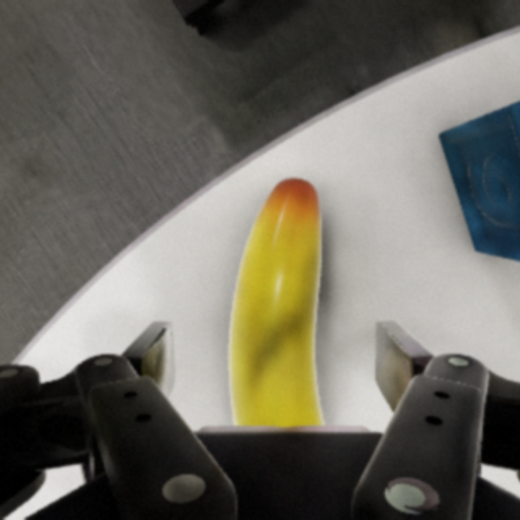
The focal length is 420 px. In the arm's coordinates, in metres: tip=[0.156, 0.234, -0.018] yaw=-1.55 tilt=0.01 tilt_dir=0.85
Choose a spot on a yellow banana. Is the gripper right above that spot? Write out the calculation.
Yellow banana: at (281, 231)
Going straight down, the gripper lands at: (271, 338)
Gap right in the image ≈ 0.005 m
Gap up in the image ≈ 0.038 m
Image right, in the arm's axes = (cos(yaw), sin(yaw)) = (cos(-1.55), sin(-1.55)) = (0.021, -1.000)
Image up, in the arm's axes = (-sin(yaw), cos(yaw)) = (1.000, 0.021)
Move = gap right × image right + gap up × image up = 0.005 × (0.021, -1.000) + 0.038 × (1.000, 0.021) = (0.038, -0.004) m
New position = tip + move = (0.156, 0.234) + (0.038, -0.004) = (0.194, 0.230) m
Length of the move = √(0.038² + (-0.004)²) = 0.038 m
Lined up (within 0.02 m)? 0.038 ≥ 0.02, so no
